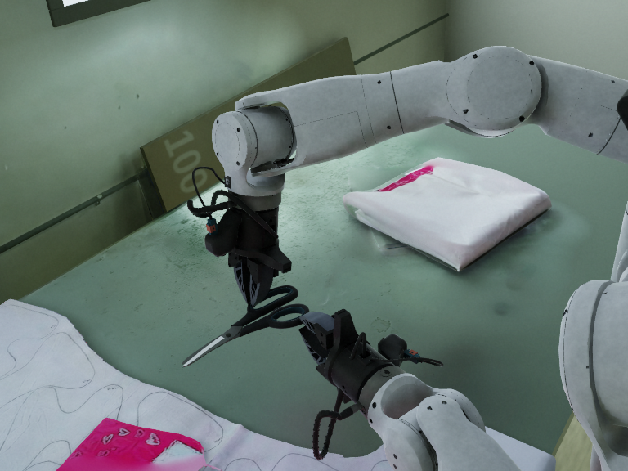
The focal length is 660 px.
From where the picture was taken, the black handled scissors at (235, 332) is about 93.6 cm away.
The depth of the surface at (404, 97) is 80.5 cm.
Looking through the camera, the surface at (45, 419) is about 102.3 cm away.
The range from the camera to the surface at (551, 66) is 78.1 cm.
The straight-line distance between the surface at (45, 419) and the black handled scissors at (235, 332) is 35.2 cm.
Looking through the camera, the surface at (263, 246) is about 91.5 cm away.
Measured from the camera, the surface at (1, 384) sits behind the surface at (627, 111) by 53.2 cm.
